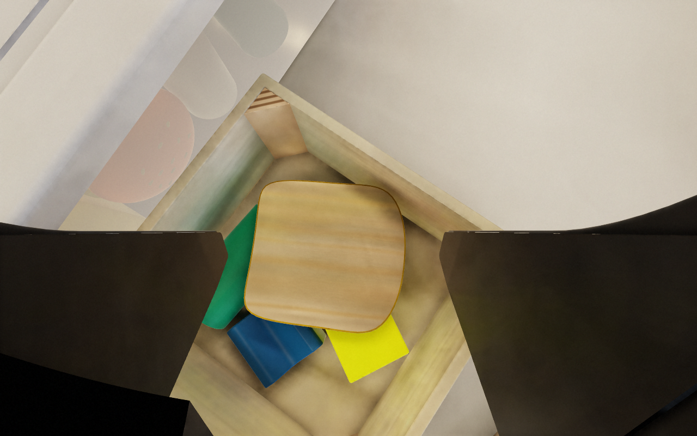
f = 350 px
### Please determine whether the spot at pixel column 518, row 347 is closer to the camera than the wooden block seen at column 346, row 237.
Yes

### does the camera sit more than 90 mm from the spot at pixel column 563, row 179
Yes

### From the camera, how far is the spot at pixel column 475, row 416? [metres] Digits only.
0.181

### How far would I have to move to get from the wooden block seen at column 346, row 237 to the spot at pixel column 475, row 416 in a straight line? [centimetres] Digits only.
11.8

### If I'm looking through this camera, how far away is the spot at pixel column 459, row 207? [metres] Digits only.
0.136

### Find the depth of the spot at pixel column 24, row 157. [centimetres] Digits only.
8.0

